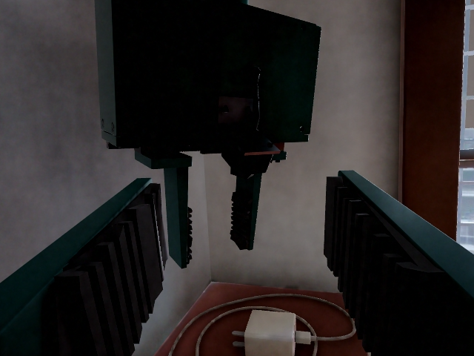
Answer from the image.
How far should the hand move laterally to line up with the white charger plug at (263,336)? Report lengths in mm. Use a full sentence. The horizontal offset in the image from the tool tip to the white charger plug at (263,336) is 20mm right.
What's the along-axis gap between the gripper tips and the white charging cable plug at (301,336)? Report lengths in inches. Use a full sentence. Depth-wise, along the approach, the white charging cable plug at (301,336) lies in front of the fingers by 7.4in.
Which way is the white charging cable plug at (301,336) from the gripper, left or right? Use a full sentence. From the hand's current position, the white charging cable plug at (301,336) is to the right.
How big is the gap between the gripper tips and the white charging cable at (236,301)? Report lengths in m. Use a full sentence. The straight-line distance between the gripper tips and the white charging cable at (236,301) is 0.385m.
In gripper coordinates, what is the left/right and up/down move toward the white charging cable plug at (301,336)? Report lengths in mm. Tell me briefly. It's 62mm right and 228mm down.
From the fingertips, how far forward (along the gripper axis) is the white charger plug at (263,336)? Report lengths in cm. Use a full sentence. Measured along the approach axis, the fingertips are short of the white charger plug at (263,336) by 17.6cm.
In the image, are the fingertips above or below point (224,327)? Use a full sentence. In the image, the fingertips are above point (224,327).
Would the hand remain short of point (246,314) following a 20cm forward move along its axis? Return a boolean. True
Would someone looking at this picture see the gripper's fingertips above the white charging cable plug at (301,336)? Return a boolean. True.
